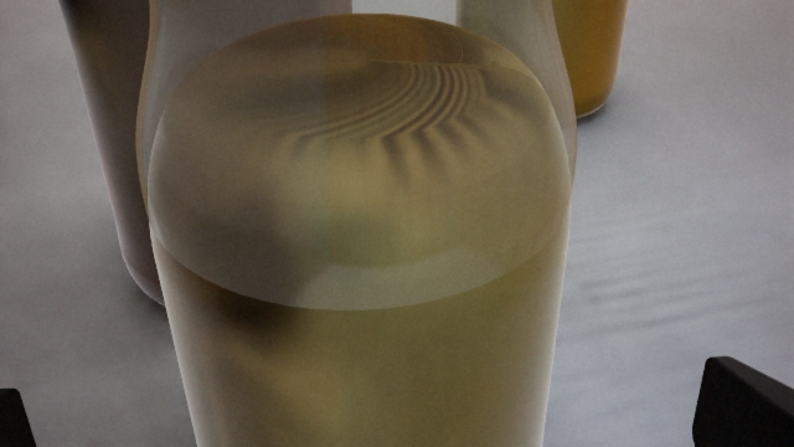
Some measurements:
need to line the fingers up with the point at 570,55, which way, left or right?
In the photo, the point at 570,55 is found to the right of the gripper.

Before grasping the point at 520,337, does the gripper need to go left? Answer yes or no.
No

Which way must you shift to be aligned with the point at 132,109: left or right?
With the gripper as reference, the point at 132,109 sits to the left.

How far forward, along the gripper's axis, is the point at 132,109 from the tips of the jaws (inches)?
Ignoring sideways offset, the point at 132,109 is ahead of the fingertips along the gripper's axis by 3.1 inches.

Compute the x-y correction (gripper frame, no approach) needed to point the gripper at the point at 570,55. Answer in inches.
To center the point at 570,55 on the tool axis, the gripper moves 2.6 inches right and 0.4 inches down.

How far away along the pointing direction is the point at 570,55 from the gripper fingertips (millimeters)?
The along-axis distance from the fingertips to the point at 570,55 works out to 170 millimeters.

